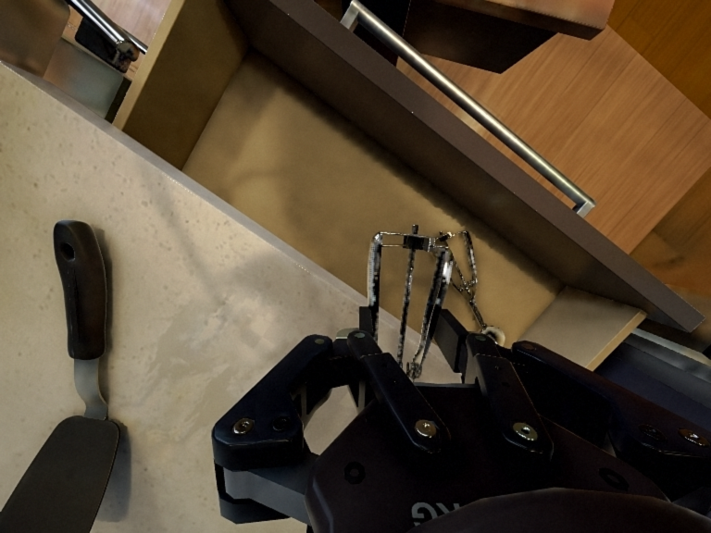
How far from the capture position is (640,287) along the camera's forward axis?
266 mm

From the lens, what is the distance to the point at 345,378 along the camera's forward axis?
0.114m

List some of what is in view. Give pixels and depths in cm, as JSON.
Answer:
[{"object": "black spatula", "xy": [78, 476], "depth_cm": 22.6}, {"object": "silver cookie scoop", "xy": [440, 290], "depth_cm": 15.0}]

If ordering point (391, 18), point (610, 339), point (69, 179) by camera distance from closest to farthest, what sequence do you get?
point (69, 179) < point (610, 339) < point (391, 18)

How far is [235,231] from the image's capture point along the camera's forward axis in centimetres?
21.2

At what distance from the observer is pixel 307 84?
34.7 centimetres

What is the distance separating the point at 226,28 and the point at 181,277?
1.010 ft

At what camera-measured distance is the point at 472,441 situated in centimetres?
6.7

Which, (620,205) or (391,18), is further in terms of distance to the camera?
(620,205)

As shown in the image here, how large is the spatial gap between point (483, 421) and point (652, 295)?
339mm

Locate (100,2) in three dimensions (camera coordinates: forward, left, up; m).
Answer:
(0.955, 0.973, 1.008)

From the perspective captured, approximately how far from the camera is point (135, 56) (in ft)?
1.050

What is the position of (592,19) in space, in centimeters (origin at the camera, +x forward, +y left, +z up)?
(29.8, -28.1, 29.3)

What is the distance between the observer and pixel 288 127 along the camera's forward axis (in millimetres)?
368

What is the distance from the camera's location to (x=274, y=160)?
377 millimetres

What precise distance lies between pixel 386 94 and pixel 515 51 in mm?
336

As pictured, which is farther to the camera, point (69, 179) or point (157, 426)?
point (157, 426)

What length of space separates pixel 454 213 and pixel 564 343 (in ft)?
0.791
